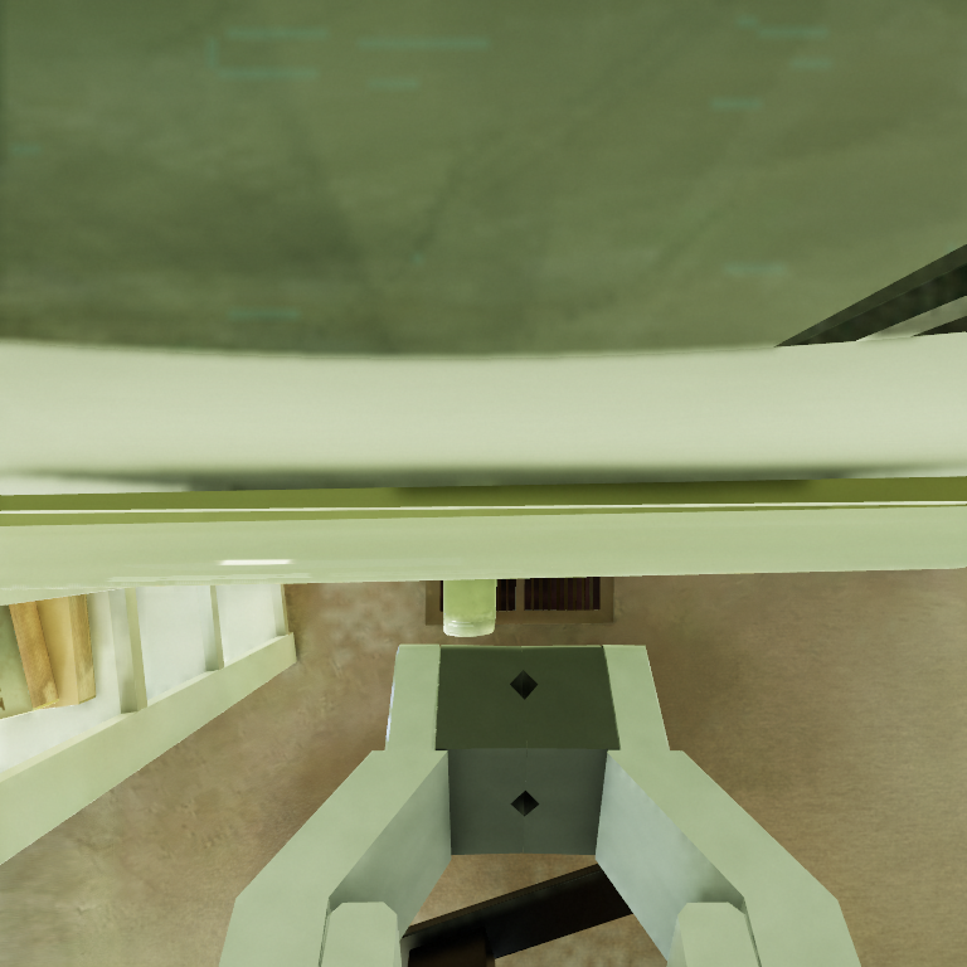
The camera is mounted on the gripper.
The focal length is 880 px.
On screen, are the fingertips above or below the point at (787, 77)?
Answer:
below
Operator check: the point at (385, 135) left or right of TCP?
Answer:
left
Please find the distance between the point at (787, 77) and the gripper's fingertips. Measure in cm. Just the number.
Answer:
20.2
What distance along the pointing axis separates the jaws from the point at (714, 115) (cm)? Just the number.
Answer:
20.0
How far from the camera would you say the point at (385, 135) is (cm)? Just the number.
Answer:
27.3
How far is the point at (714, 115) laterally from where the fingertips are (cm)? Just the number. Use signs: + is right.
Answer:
+6.4
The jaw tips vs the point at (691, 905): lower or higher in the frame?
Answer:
higher
